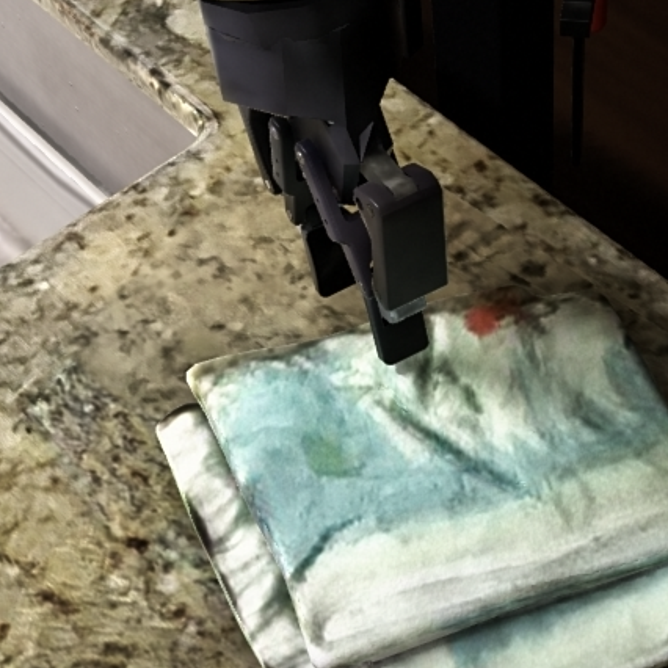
Question: How far does pixel [261, 602] lie from the point of view of this shot? Report lengths in meters. No need to be exact. Number only.
Answer: 0.70

Question: Which sits further from the lens, pixel [563, 162] or pixel [127, 242]?
Answer: pixel [563, 162]

Question: From pixel [353, 501], how far is pixel [261, 602]? Report lengths in meters. No need to be exact. Number only.
Answer: 0.05

Question: How far is pixel [408, 242] from me, looking through this camera? Report lengths in meters. No need to be exact. Number only.
Answer: 0.67

Question: How far does the camera sit from pixel [367, 341]? Report lengths in meters. No need to be exact. Number only.
Answer: 0.77

